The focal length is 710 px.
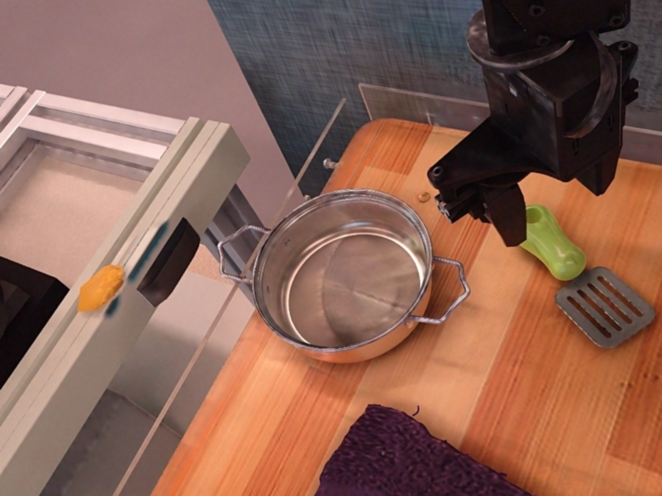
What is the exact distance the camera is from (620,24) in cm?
22.6

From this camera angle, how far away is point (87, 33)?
158.8 cm

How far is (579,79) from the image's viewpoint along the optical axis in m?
0.236

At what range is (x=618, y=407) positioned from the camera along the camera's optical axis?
0.322 meters

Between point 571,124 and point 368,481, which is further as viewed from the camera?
point 368,481

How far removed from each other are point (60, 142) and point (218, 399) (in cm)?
30.2

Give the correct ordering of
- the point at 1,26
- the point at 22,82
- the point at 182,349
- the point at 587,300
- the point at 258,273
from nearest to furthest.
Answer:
the point at 587,300
the point at 258,273
the point at 182,349
the point at 22,82
the point at 1,26

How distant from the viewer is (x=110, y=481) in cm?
63.4

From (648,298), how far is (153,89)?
4.008ft

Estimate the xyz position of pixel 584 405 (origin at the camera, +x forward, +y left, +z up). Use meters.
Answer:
(0.327, -0.116, -0.072)

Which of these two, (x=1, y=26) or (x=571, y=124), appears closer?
(x=571, y=124)

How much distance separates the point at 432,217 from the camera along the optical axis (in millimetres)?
408

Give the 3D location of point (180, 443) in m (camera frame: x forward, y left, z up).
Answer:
(0.377, 0.079, -0.103)

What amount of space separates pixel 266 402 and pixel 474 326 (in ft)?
0.378

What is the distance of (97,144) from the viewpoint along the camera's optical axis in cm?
55.1

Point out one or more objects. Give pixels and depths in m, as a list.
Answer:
- metal pan (369, 276): 0.397 m

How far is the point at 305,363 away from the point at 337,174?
12.8cm

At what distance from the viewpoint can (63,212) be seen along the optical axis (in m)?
0.581
